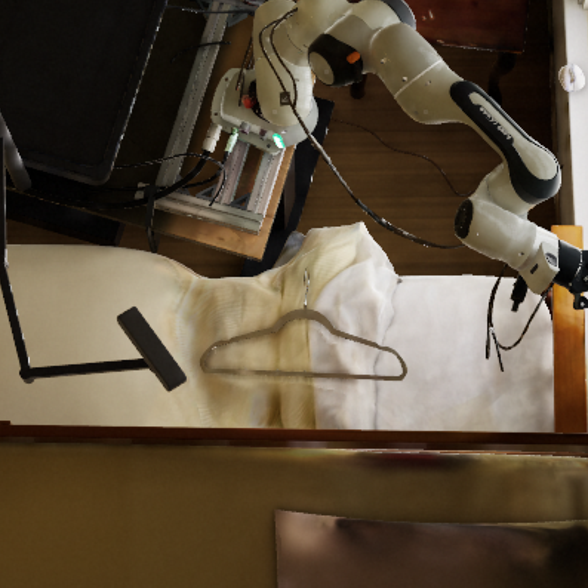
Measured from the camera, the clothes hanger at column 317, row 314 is 4.48 metres away.
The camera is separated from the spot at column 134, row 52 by 4.49 metres.
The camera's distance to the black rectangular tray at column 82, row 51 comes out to 4.49 metres.
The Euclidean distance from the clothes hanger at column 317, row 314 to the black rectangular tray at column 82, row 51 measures 0.73 metres.
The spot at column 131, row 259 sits 4.58 metres from the camera.
